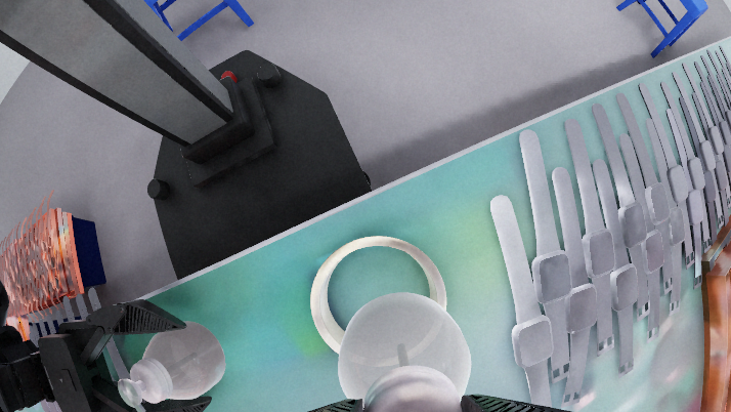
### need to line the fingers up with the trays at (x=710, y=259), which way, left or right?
right

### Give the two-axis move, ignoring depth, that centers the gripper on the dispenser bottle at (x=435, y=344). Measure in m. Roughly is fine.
You'd go 0.01 m right and 0.02 m up.

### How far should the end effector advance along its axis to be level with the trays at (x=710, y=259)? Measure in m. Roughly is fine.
Estimated 0.13 m.

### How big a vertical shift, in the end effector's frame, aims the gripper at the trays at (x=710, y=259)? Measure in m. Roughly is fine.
Around 0.01 m up, I think.

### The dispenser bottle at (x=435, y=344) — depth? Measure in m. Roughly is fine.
Somewhere near 0.11 m.

